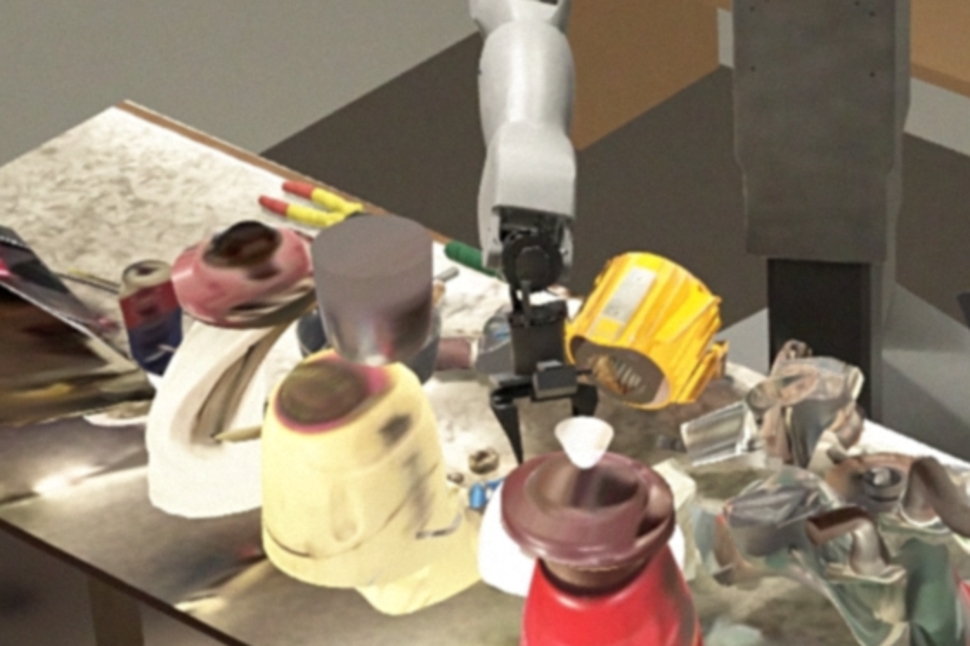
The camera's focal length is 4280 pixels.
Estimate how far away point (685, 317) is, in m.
4.63
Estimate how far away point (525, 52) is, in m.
4.67
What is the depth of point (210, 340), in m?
4.47
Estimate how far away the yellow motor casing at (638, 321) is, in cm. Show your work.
Real span: about 17.5 cm
Opposite edges: (604, 267), (690, 401)
Apparent span = sqrt((690 - 604)^2 + (401 - 267)^2) = 159 px
Distance from the camera = focal length * real span / apparent span = 4280 * 17.5 / 159 = 471.1 cm
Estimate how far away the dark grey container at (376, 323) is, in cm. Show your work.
Real span: about 15.5 cm
Opposite edges: (370, 214), (375, 366)
Apparent span = sqrt((375 - 370)^2 + (366 - 214)^2) = 152 px
Distance from the camera = focal length * real span / apparent span = 4280 * 15.5 / 152 = 436.4 cm
